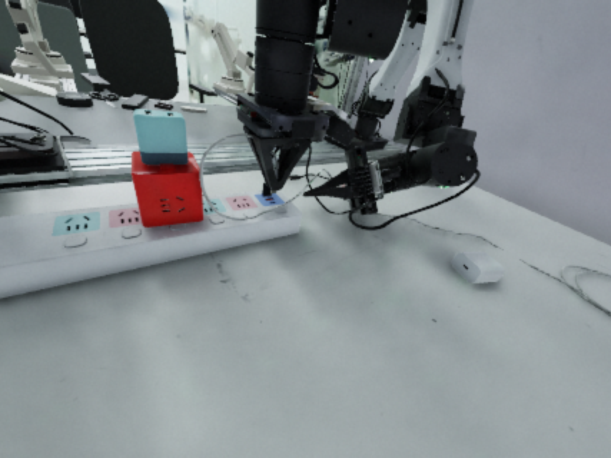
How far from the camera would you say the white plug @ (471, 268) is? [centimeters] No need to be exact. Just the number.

33

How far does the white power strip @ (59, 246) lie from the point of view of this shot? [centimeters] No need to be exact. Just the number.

21

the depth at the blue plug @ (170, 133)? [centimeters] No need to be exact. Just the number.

22

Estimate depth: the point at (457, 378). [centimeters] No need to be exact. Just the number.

22

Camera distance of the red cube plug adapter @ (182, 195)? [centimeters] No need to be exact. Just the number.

24

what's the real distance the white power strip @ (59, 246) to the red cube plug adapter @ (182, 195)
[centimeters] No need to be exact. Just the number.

11

